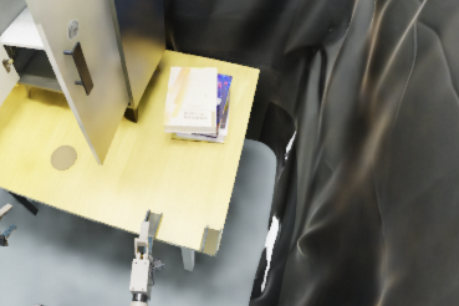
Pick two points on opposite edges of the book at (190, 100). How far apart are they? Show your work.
Real size ~ 16.1 cm
Opposite edges: (166, 100), (216, 100)
Size in pixels = 216 - 166 = 50 px
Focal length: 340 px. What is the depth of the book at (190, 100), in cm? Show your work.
Depth = focal length * real size / size in pixels = 340 * 16.1 / 50 = 109.5 cm
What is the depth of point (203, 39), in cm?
131.2
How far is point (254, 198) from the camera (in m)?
1.890
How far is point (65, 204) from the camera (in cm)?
102.3
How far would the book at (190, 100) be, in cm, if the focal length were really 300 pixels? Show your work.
Depth = focal length * real size / size in pixels = 300 * 16.1 / 50 = 96.6 cm
